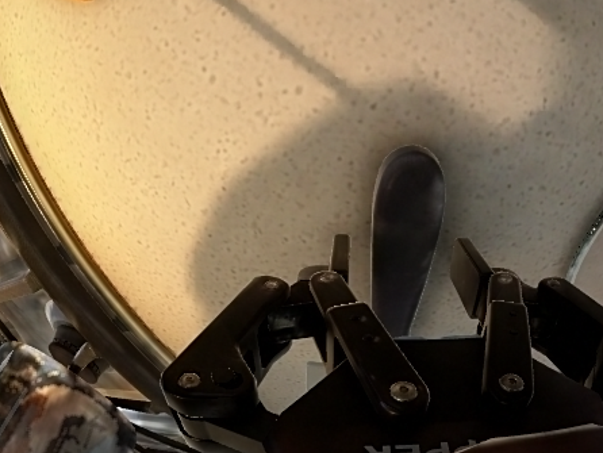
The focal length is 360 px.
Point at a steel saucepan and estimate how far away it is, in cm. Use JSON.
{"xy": [39, 419], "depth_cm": 13.7}
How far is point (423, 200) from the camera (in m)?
0.144
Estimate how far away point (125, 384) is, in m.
0.320
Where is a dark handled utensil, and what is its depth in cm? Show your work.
Location: (402, 244)
Endpoints: (372, 237), (436, 244)
Apparent size = sqrt((436 - 372)^2 + (244 - 237)^2) = 64 px
Real size ≈ 2.9 cm
Depth = focal length * real size / apparent size = 360 * 2.9 / 64 = 16.3 cm
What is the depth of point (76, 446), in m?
0.146
